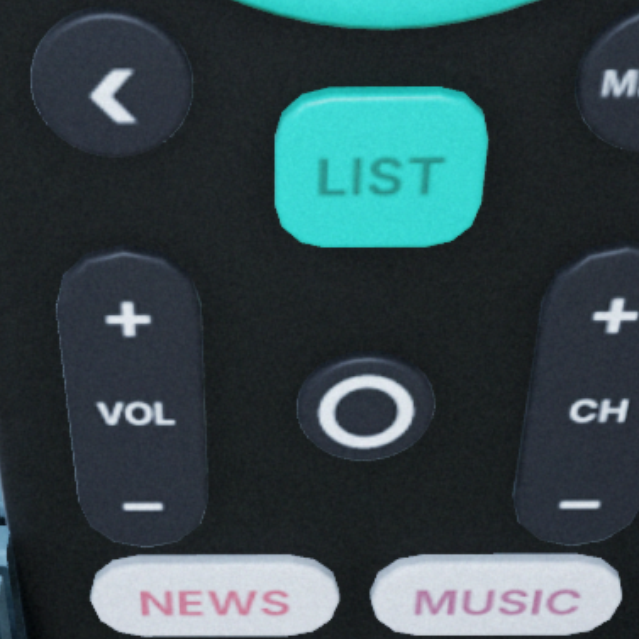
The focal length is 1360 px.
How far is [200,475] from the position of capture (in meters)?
0.079

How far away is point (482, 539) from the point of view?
3.33 inches

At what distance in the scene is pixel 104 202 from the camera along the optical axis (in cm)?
6.9

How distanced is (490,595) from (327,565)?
1.0cm

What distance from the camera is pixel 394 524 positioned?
3.28 inches

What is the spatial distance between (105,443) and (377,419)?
0.016 m

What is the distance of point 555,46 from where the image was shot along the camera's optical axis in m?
0.065

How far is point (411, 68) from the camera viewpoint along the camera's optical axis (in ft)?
0.214

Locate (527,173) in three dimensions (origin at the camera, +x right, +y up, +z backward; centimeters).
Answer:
(1.0, 0.7, -6.9)

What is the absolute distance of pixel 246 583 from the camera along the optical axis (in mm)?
85

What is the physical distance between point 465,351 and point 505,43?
18 millimetres

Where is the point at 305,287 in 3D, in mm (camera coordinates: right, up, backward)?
(-1, 2, -73)

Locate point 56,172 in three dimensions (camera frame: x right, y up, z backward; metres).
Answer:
(-0.013, 0.007, -0.068)

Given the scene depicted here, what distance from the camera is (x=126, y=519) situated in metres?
0.081

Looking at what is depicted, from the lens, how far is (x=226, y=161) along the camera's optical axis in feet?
0.222

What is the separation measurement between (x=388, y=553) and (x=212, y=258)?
2.5 centimetres
